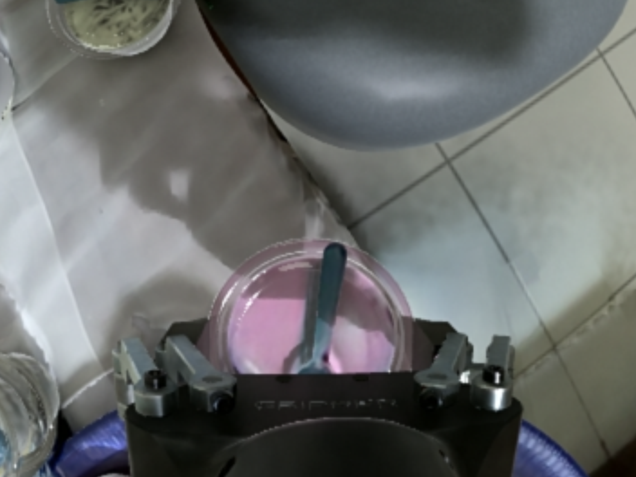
| estimated 3D distance, the point at (109, 438) to the point at (515, 17) | 52 centimetres |
| the point at (515, 17) range from camera | 50 centimetres |
| the point at (109, 438) depth (from camera) | 30 centimetres |
| the point at (261, 53)/the point at (336, 420) closer to camera | The point at (336, 420) |
| the point at (470, 116) distance from viewpoint | 53 centimetres |
